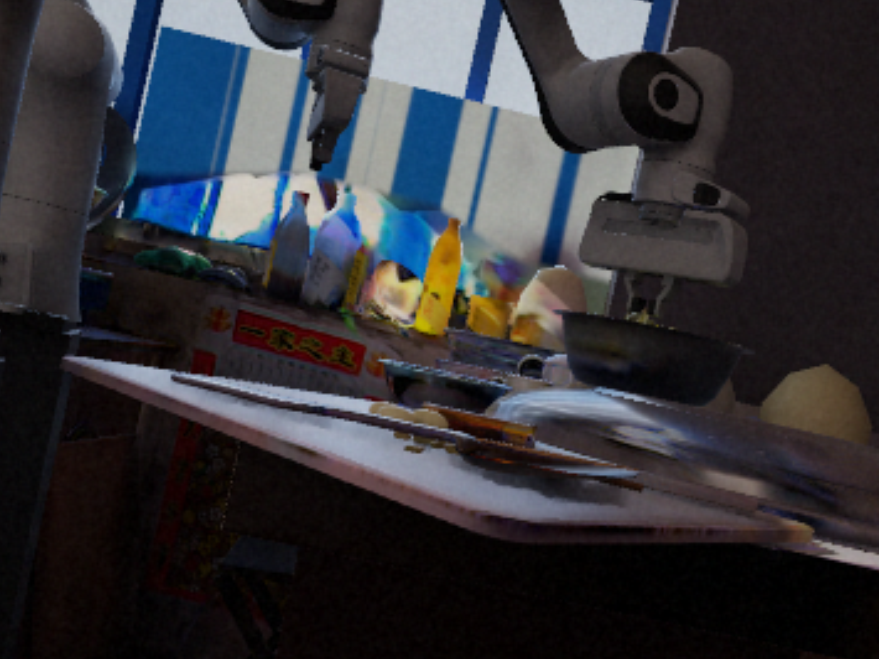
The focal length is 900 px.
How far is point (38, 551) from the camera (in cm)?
139.4
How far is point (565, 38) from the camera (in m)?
1.001
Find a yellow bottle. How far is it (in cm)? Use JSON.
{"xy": [441, 266], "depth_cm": 180.8}
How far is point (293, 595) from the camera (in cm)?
59.4
